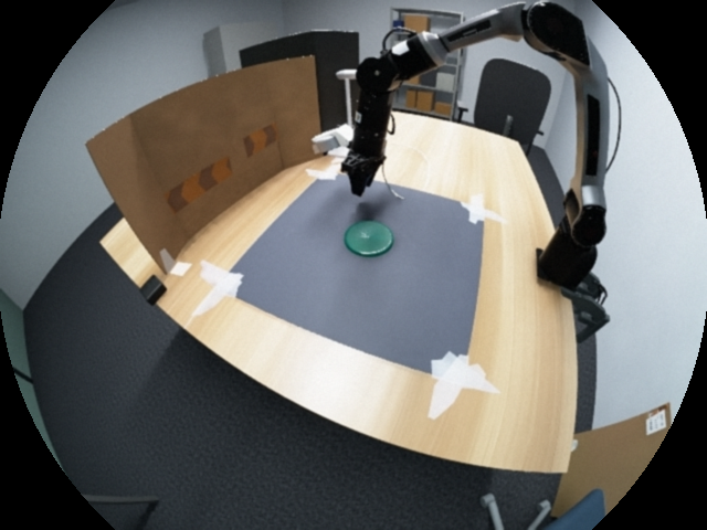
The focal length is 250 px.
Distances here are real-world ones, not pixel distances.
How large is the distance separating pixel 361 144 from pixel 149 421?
1.44 meters

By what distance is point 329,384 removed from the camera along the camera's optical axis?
274 mm

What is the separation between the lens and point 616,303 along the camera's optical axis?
813mm

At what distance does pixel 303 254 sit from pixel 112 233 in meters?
0.69

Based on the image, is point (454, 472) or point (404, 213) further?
point (454, 472)

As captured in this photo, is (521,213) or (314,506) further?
(314,506)

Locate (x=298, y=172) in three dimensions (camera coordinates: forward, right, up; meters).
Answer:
(0.608, -0.145, 0.244)

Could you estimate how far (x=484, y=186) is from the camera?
563mm

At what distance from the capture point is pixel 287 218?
48.1 cm

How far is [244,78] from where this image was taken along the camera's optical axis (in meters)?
0.38

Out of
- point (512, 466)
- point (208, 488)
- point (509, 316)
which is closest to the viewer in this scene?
point (512, 466)

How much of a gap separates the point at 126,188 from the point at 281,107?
0.40m

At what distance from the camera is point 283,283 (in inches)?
14.77

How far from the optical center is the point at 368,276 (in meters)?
0.38

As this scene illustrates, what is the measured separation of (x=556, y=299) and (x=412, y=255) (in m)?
0.28

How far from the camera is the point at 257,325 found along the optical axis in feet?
1.08

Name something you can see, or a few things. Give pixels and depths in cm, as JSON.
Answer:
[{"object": "green round disc", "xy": [363, 243], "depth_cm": 41.9}, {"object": "power brick", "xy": [152, 293], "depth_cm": 33.7}]

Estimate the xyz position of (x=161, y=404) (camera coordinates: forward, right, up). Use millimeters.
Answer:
(795, -930, -678)
